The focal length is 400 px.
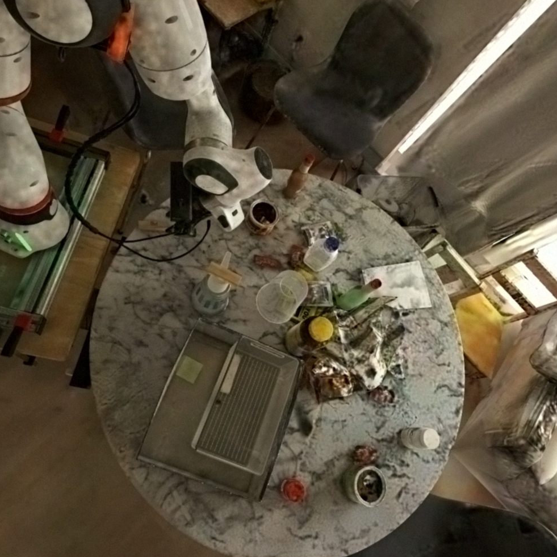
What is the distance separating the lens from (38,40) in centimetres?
197.7

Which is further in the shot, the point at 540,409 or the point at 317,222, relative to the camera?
the point at 540,409

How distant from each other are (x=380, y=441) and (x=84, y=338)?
119.6 centimetres

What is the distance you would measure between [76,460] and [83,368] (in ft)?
1.093

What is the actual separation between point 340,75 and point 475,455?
1.809m

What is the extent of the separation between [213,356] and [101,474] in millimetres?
862

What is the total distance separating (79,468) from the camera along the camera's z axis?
1439mm

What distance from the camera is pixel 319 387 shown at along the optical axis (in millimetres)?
956

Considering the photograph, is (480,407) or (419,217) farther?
(419,217)

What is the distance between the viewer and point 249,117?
221.9 cm

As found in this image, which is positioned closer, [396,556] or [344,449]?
[344,449]

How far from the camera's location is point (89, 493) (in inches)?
56.03

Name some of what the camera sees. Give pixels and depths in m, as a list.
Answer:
- chair [392,38]: 1.701 m
- clear plastic bin [241,423]: 0.941 m
- snack bag [315,363]: 0.973 m
- green note [191,364]: 0.952 m

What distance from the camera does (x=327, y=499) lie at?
948 mm

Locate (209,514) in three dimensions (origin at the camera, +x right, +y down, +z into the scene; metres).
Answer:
(-0.150, 0.515, 0.864)

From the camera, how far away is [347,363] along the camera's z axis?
1.022 meters

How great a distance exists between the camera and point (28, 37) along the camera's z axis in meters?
0.511

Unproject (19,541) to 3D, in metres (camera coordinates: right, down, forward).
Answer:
(-0.864, 0.880, 1.321)
